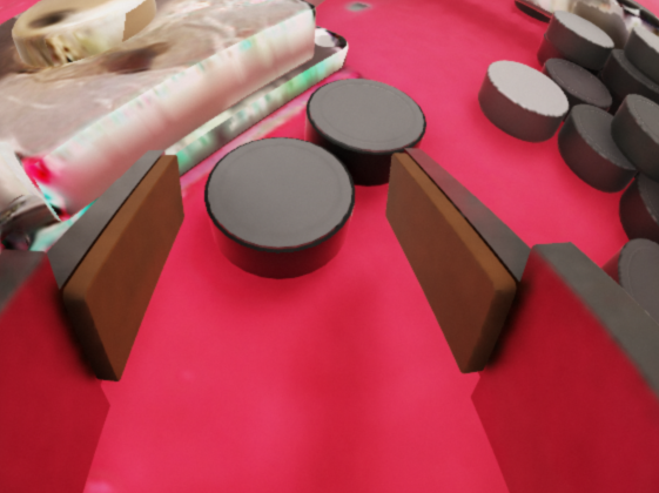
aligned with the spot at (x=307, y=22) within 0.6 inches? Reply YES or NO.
NO
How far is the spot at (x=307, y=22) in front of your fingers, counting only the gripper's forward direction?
5.4 centimetres
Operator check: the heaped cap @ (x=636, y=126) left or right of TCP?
Right
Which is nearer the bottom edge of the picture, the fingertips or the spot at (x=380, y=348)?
The spot at (x=380, y=348)
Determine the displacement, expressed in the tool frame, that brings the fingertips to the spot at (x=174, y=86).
Left 2.7 centimetres, up 1.9 centimetres, forward 2.0 centimetres
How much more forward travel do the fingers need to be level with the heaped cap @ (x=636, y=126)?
1.6 centimetres
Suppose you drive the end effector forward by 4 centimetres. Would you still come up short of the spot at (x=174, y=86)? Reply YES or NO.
NO
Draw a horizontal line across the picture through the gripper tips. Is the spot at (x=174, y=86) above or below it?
Above
